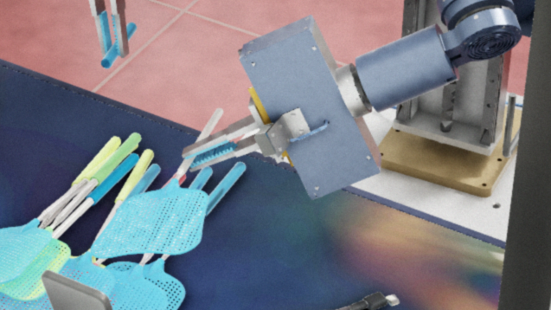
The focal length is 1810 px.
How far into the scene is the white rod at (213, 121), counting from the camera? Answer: 1.83 m.
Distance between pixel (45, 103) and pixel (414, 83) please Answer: 0.53 m.
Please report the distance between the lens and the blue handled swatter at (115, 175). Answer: 1.92 m.
